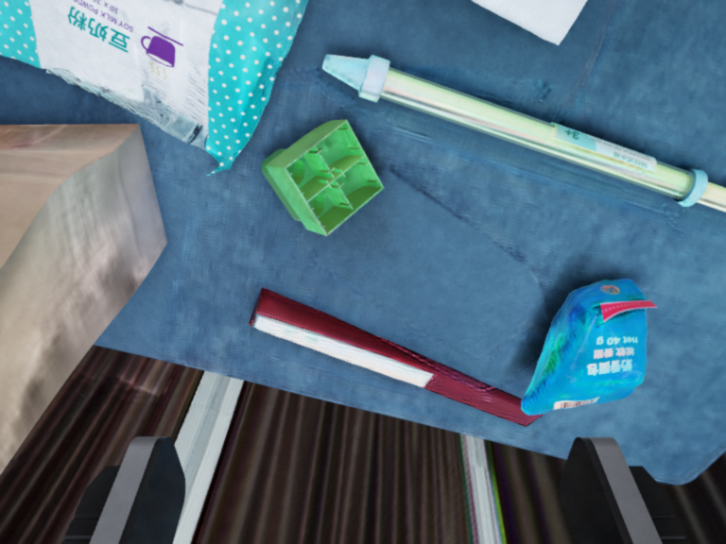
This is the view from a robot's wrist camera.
how far ahead of the gripper tips is the green holder at pixel column 314, row 178 along its axis
Roughly is fine. 32 centimeters
What's the sideways correction so the jaws line up with the green holder at pixel column 314, row 178? Roughly is fine. left: 4 centimeters
The blue snack pouch at pixel column 613, row 346 sits on which side of the fingers, left or right? right
side-to-side offset of point column 406, row 179 from fingertips
Roughly is fine. right: 3 centimeters
Is the gripper going to be short of the blue snack pouch at pixel column 613, row 346 even after moving 34 centimeters in the direction it points? Answer yes or no. no
Check the distance from my fingertips to point column 370, row 326. Roughly is fine. 42 centimeters
What is the remaining forward travel for the fingers to reach point column 48, row 76? Roughly is fine. 35 centimeters
Measure the sideways offset of point column 48, row 76 from the jaws. Roughly is fine. left: 24 centimeters
